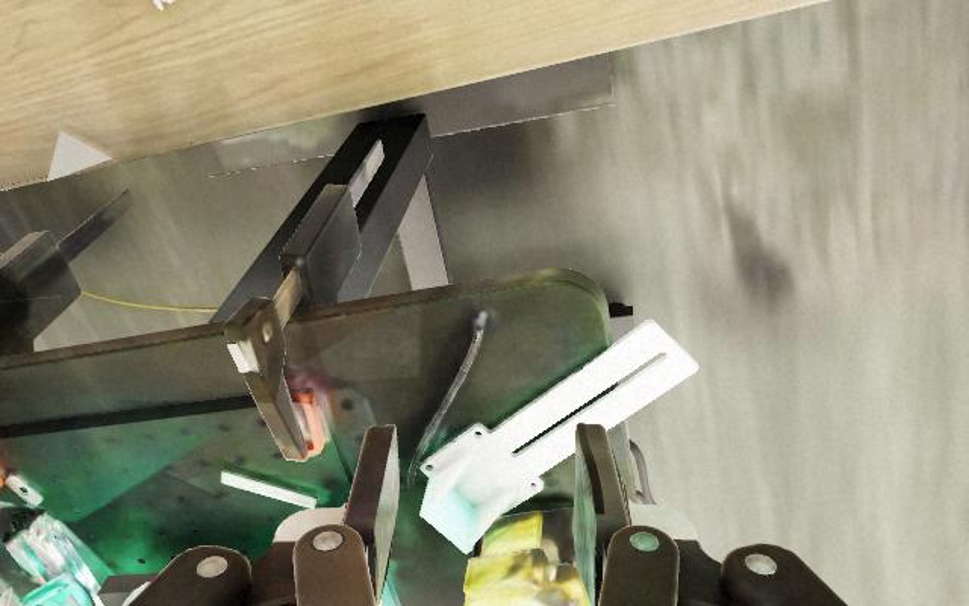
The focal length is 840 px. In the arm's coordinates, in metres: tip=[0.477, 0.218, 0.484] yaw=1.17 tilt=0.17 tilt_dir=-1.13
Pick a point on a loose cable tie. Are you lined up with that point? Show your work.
Loose cable tie: at (411, 471)
Where the gripper would land: (558, 28)
Offset right in the image ≈ -0.071 m
Offset up in the image ≈ -0.219 m
Image right, in the arm's axes = (cos(yaw), sin(yaw)) = (cos(1.17), sin(1.17)) = (0.390, 0.921)
Image up, in the arm's axes = (-sin(yaw), cos(yaw)) = (-0.921, 0.390)
Move = offset right · image right + offset up · image up = -0.071 · (0.390, 0.921) + (-0.219) · (-0.921, 0.390) = (0.174, -0.151) m
Target = tip + move = (0.477, 0.218) + (0.174, -0.151) = (0.651, 0.067) m
Distance to move = √(0.174² + (-0.151)²) = 0.230 m
Lined up (within 0.02 m)? 0.230 ≥ 0.02, so no
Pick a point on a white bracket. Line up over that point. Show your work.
White bracket: at (468, 490)
Where the gripper would land: (558, 28)
Offset right in the image ≈ -0.035 m
Offset up in the image ≈ -0.229 m
Image right, in the arm's axes = (cos(yaw), sin(yaw)) = (cos(1.17), sin(1.17)) = (0.390, 0.921)
Image up, in the arm's axes = (-sin(yaw), cos(yaw)) = (-0.921, 0.390)
Move = offset right · image right + offset up · image up = -0.035 · (0.390, 0.921) + (-0.229) · (-0.921, 0.390) = (0.197, -0.122) m
Target = tip + move = (0.477, 0.218) + (0.197, -0.122) = (0.674, 0.096) m
Distance to move = √(0.197² + (-0.122)²) = 0.232 m
Lined up to begin with (within 0.02 m)? 0.232 ≥ 0.02, so no
